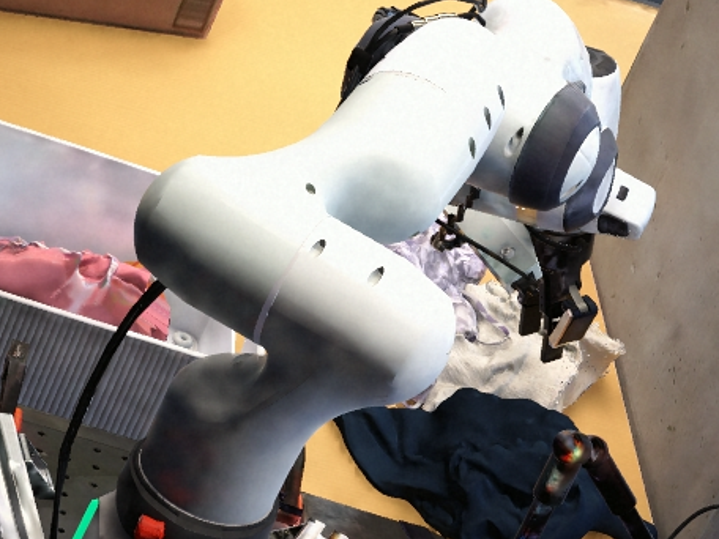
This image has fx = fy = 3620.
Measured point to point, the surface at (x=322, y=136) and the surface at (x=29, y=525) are 1.4 feet apart.
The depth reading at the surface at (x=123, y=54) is 13.0 feet.
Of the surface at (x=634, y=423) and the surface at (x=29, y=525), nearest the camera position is the surface at (x=29, y=525).
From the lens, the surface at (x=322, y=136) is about 9.0 feet away.
